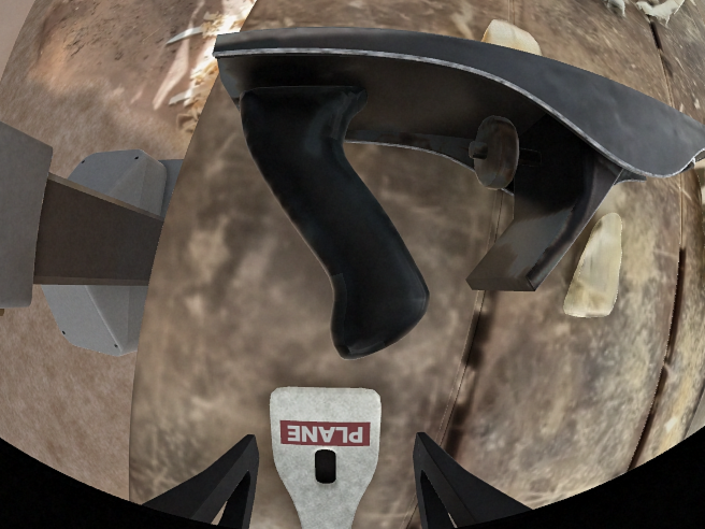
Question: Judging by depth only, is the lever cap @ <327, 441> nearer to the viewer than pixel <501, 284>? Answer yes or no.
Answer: no

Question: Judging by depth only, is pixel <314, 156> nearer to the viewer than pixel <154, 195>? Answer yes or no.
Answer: yes

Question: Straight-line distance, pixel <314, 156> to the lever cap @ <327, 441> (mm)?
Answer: 106 mm

